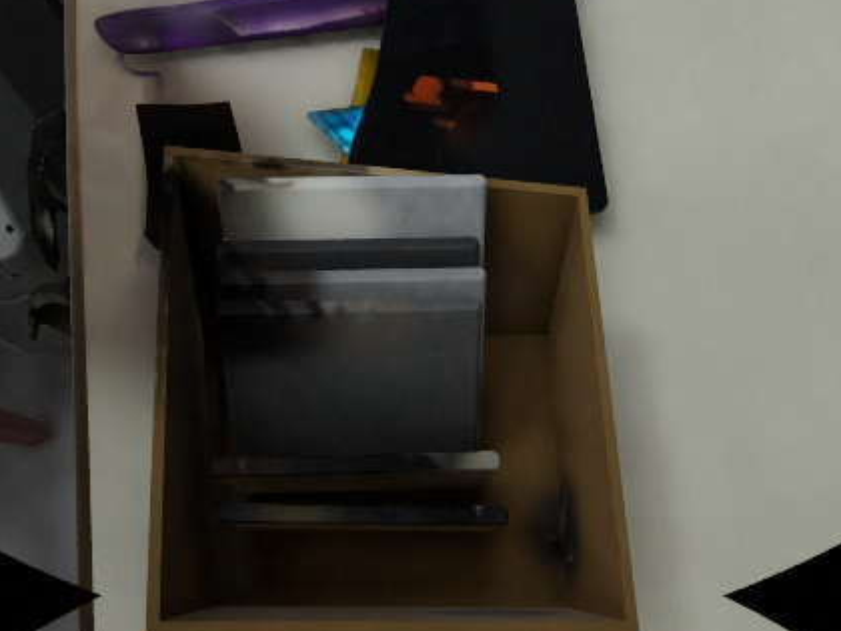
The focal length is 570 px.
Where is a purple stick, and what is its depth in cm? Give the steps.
Pixel: (359, 5)
Opposite edges: (100, 36), (386, 0)
Size in pixels = sqrt((386 - 100)^2 + (36 - 0)^2) = 288 px
True size: about 11.4 cm
Distance = focal length * true size / size in pixels = 570 * 11.4 / 288 = 22.6 cm
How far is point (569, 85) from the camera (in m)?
0.217
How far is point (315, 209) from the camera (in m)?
0.160
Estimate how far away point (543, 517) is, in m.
0.179
